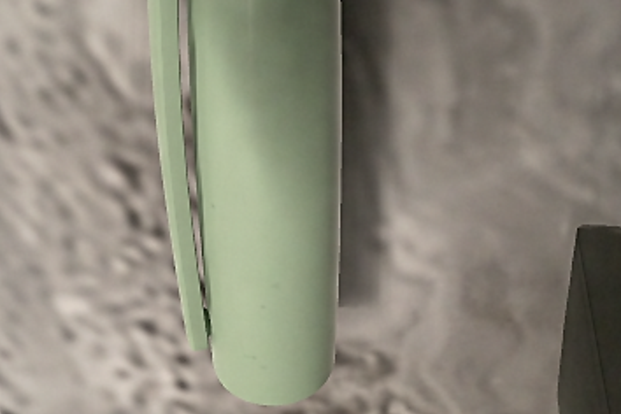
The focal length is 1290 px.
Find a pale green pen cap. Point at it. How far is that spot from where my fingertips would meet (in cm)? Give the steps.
Where the fingertips would meet: at (278, 344), depth ≈ 7.8 cm
Pale green pen cap: at (286, 11), depth ≈ 9.9 cm
Forward = object depth - fingertip depth = 9.9 - 7.8 = 2.1 cm
Right of the fingertips ≈ 0.0 cm
Down from the fingertips ≈ -2.3 cm
Straight-line distance = √(forward² + right² + down²) = √(2.1² + 0.0² + (-2.3)²) = 3.1 cm
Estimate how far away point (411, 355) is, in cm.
14.5
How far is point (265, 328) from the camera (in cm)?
12.2
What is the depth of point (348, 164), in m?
0.13
